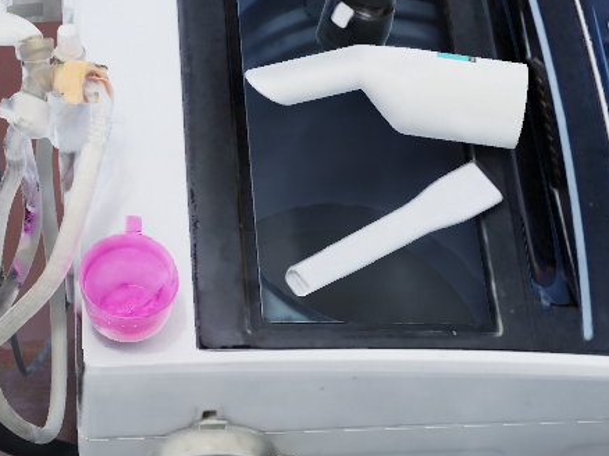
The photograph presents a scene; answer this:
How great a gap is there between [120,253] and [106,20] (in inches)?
11.02

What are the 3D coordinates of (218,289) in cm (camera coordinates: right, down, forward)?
(-7.1, 5.2, 139.5)

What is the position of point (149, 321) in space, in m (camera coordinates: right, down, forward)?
(-0.122, 0.074, 1.317)

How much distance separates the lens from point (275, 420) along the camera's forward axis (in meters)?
1.438

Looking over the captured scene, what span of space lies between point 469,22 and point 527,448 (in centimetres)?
41.0

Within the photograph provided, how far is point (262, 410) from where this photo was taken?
4.662ft

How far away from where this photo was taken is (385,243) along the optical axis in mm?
1436

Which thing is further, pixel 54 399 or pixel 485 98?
pixel 54 399

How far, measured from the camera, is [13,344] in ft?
5.991

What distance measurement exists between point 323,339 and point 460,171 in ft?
0.704

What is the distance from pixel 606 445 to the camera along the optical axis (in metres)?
1.534

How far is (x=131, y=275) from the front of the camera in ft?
4.539

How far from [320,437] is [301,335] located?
0.132 m

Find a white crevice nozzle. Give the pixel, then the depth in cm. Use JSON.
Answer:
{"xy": [402, 227], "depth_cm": 144.7}

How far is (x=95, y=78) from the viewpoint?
4.419ft

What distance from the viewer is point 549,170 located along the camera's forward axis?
157.1cm

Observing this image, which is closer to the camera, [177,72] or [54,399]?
[177,72]

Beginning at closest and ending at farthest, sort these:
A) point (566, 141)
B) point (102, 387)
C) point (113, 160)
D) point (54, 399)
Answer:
point (102, 387), point (113, 160), point (566, 141), point (54, 399)

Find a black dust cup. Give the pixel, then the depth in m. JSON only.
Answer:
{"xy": [348, 2], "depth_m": 1.563}
